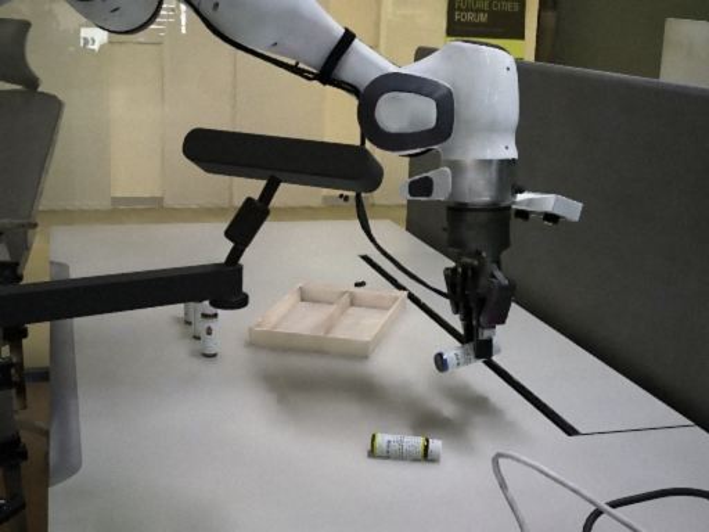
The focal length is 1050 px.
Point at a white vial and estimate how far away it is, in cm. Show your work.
Position in the image: (457, 352)
Endpoints: (434, 364), (473, 352)
Apparent size = sqrt((473 - 434)**2 + (364 - 352)**2) = 41 px
Physical size ~ 4.7 cm
Distance = focal length * physical size / apparent size = 1050 * 4.7 / 41 = 120.4 cm
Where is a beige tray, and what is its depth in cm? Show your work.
Position in the image: (324, 320)
Endpoints: (265, 313), (393, 325)
Apparent size = sqrt((393 - 265)**2 + (325 - 313)**2) = 129 px
Physical size ~ 19.8 cm
Distance = focal length * physical size / apparent size = 1050 * 19.8 / 129 = 161.2 cm
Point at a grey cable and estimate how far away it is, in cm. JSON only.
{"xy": [540, 470], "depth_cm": 82.9}
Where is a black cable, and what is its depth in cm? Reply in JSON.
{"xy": [639, 498], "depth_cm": 83.0}
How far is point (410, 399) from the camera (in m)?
1.35
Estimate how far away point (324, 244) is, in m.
2.21
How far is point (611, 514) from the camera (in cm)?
77.5
